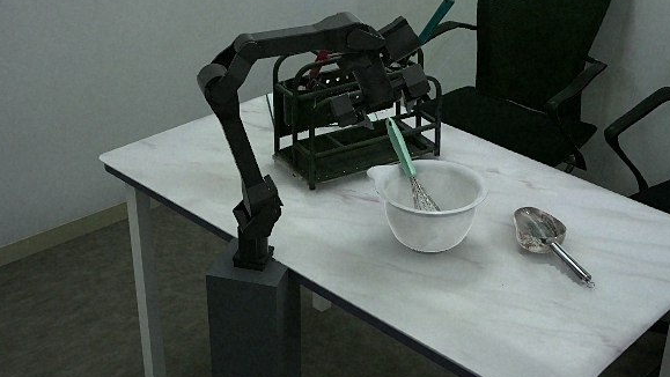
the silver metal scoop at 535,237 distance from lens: 6.4 ft
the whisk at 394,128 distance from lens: 6.7 ft
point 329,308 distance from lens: 10.0 ft
